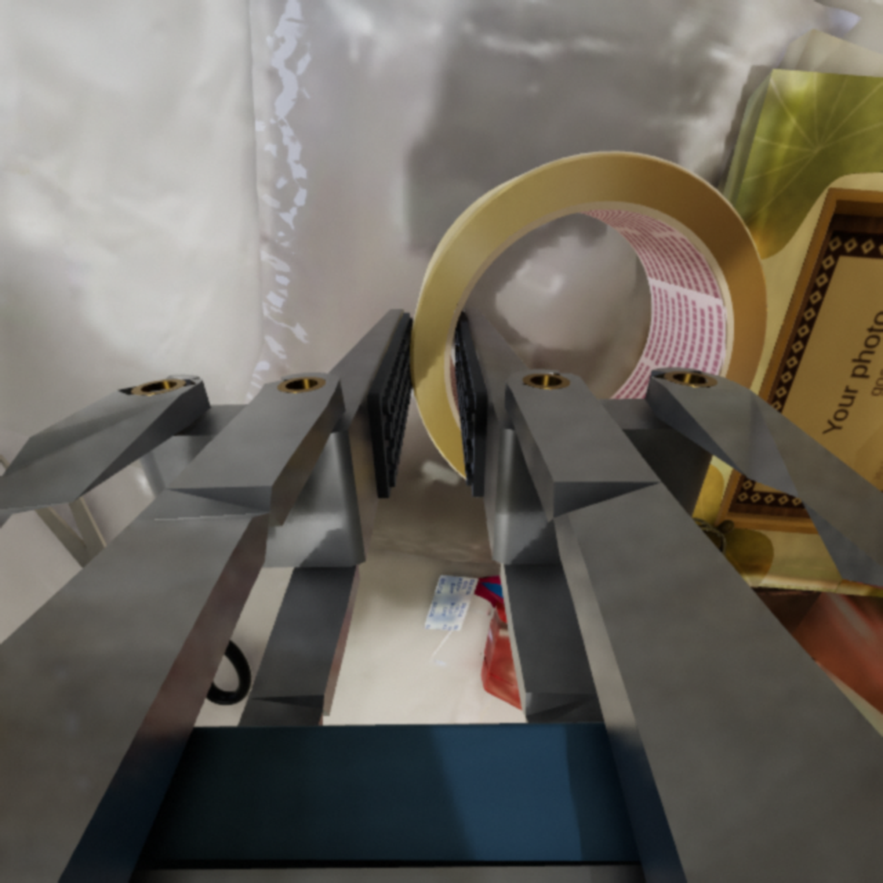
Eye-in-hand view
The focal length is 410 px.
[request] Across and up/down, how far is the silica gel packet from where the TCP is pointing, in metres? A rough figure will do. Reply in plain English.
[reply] Lining up the fingers on the silica gel packet means moving them 0.01 m to the right and 0.18 m down.
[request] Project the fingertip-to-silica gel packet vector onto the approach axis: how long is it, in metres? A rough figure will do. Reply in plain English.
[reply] Along where the gripper points, the separation between its tips and the silica gel packet is 0.06 m.
